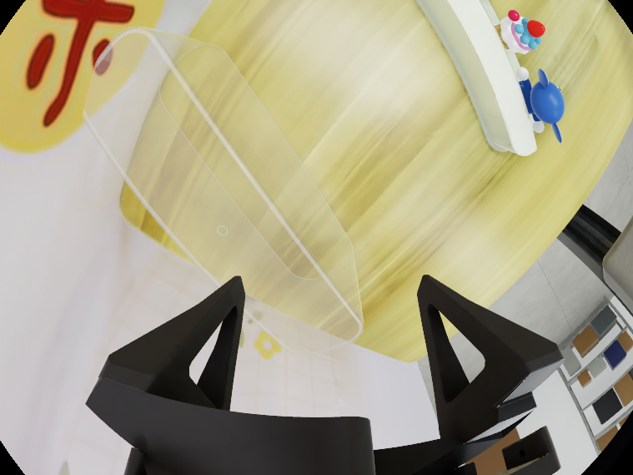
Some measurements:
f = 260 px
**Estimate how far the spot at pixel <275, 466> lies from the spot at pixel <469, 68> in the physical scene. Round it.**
Around 12 inches.

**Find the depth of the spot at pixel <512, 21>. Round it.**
It's roughly 5 inches from the lens.

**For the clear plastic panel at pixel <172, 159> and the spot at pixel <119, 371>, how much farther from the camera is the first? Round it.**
4 inches.

